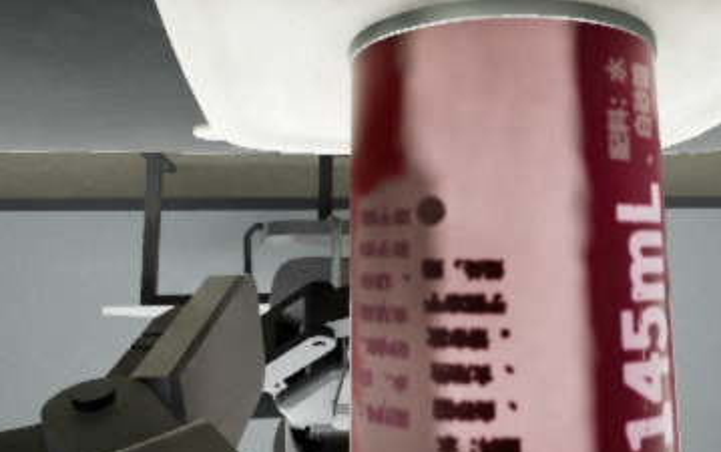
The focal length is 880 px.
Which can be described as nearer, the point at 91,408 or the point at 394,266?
the point at 91,408

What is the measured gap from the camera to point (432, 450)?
4.84 inches

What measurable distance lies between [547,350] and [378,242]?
0.099 ft

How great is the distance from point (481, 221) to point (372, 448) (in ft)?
0.121

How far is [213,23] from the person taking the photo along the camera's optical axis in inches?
5.65

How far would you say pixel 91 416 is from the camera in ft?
0.353

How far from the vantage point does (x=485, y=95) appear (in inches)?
4.92

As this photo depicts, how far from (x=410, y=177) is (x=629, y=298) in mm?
36

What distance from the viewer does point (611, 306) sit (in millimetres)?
123

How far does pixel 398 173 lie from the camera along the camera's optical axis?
131mm

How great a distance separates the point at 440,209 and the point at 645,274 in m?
0.032

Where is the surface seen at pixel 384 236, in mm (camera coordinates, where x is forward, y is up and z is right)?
(132, -1, 4)

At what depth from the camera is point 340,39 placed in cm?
14.7

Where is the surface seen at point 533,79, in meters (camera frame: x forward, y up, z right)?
(0.124, 0.021, 0.025)

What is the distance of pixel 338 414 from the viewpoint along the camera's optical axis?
362 mm

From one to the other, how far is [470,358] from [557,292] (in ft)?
0.049

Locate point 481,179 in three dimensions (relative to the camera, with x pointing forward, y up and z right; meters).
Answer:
(0.124, 0.006, 0.017)

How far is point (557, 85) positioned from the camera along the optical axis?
0.125m
